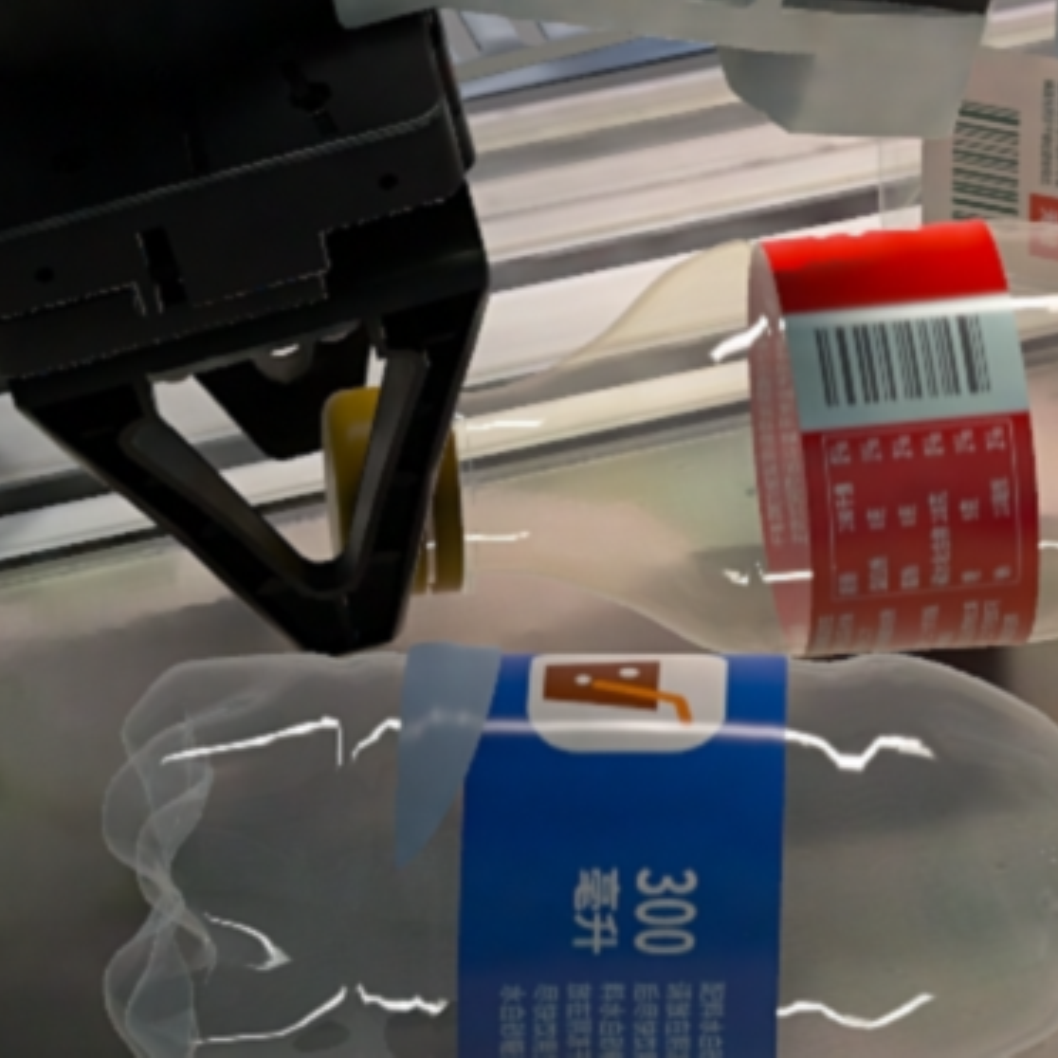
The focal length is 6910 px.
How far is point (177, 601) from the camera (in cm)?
99.4
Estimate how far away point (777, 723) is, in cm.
88.0
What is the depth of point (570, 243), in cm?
107.2
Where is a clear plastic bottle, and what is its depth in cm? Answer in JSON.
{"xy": [868, 399], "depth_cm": 94.7}
